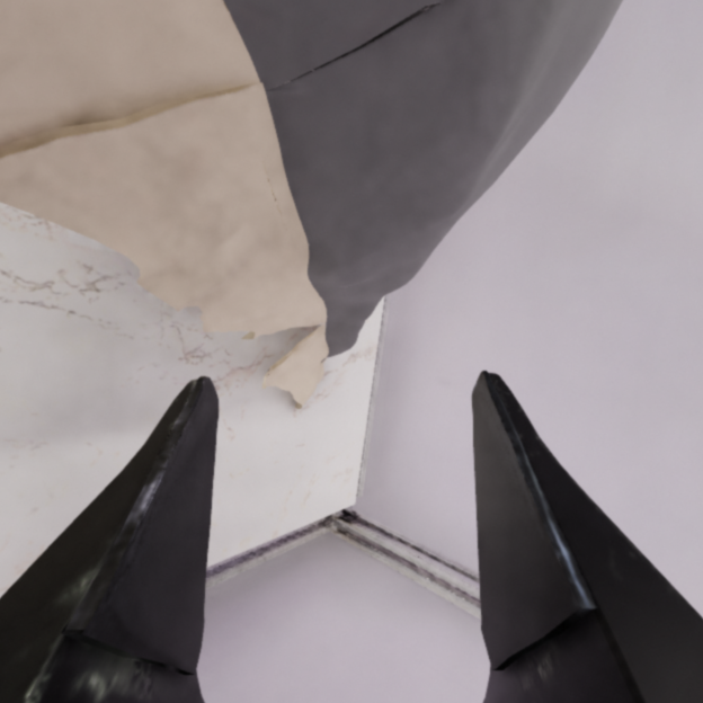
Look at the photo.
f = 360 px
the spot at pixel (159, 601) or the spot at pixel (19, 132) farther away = spot at pixel (159, 601)
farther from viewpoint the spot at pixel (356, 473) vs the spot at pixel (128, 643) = spot at pixel (356, 473)
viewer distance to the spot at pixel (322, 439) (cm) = 39.5
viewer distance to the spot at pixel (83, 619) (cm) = 6.6
